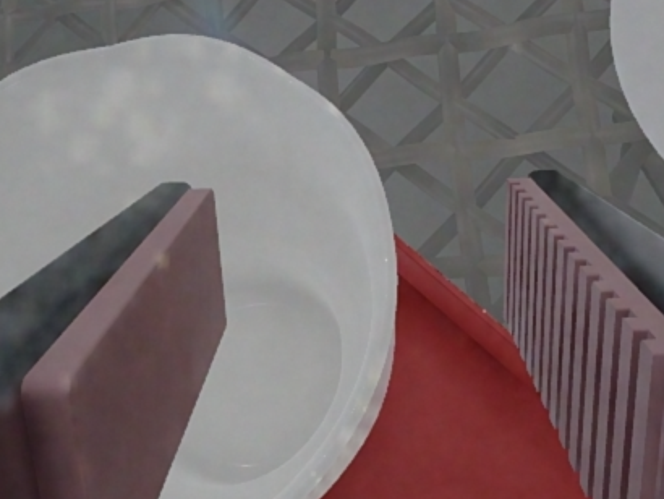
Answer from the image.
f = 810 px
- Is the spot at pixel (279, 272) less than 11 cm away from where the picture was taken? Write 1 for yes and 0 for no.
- 0
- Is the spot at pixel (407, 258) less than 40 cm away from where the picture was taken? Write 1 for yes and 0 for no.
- 1
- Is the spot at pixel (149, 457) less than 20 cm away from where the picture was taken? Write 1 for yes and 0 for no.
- 1
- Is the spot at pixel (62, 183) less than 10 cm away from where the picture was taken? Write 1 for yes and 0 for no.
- 0
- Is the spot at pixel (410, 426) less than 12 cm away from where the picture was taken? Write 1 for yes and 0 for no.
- 0
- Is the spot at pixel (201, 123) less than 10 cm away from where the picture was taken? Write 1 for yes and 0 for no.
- 0
